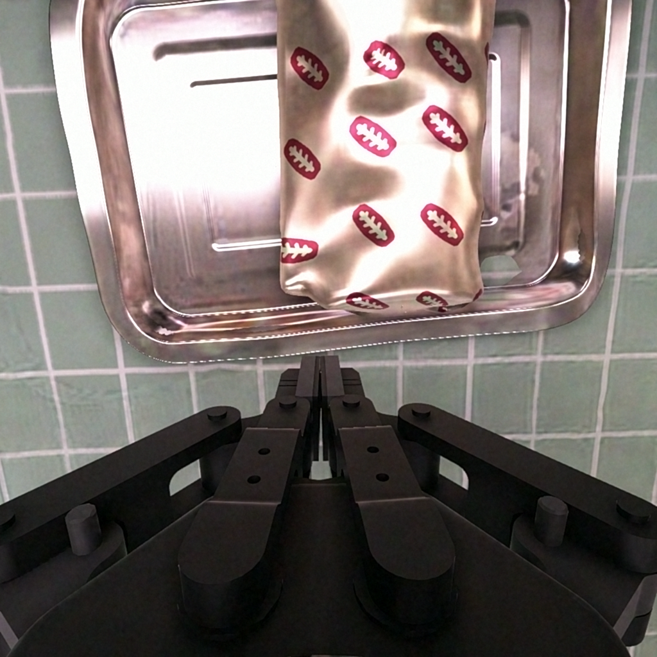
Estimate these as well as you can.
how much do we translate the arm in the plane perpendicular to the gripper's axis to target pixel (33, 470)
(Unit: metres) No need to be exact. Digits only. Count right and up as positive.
(-0.17, -0.08)

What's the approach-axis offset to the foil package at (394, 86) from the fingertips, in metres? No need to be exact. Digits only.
0.05

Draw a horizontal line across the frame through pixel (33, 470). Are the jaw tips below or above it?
above

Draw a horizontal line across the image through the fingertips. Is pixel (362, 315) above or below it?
above

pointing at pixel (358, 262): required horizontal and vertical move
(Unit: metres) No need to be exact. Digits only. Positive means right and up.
(0.02, 0.04)

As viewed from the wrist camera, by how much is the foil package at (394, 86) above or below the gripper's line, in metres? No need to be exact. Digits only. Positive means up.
0.11

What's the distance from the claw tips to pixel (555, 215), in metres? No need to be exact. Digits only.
0.16

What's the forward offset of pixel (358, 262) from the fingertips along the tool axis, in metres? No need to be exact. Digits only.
0.04

